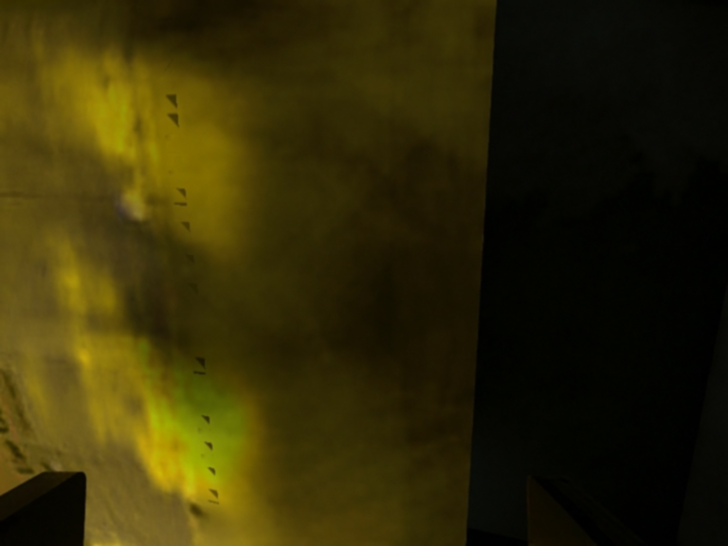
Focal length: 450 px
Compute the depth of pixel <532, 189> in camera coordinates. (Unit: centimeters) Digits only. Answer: 19.9
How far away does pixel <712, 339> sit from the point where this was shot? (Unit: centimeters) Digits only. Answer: 19.2
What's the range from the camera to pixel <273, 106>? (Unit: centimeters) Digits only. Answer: 11.9
